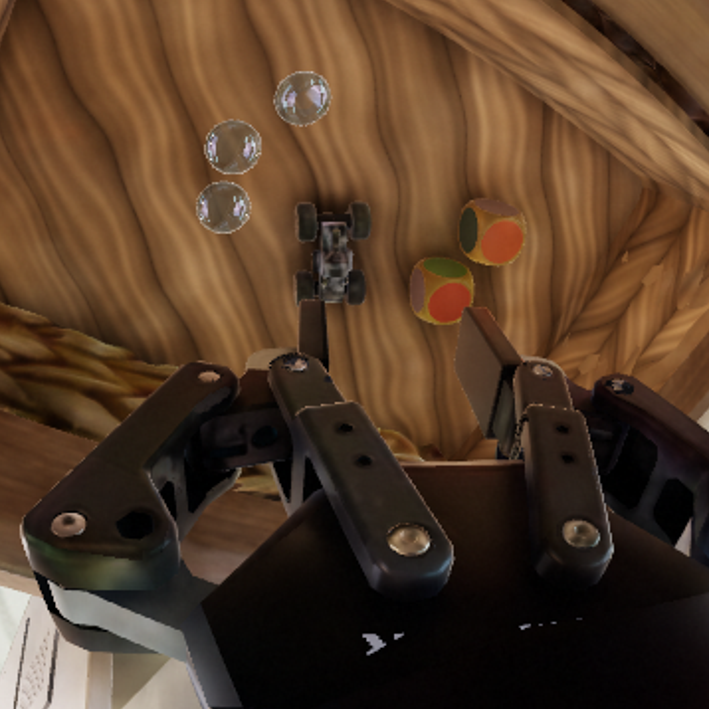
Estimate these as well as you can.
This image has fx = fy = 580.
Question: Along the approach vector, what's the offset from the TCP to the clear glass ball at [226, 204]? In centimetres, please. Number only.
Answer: 3.0

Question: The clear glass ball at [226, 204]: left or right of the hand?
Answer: left

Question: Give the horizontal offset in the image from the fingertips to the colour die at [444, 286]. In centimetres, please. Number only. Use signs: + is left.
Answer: -2.4

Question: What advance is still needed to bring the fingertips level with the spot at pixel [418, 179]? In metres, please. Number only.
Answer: 0.048

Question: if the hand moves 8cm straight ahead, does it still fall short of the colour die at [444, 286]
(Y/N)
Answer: N.

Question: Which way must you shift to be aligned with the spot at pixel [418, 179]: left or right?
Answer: right

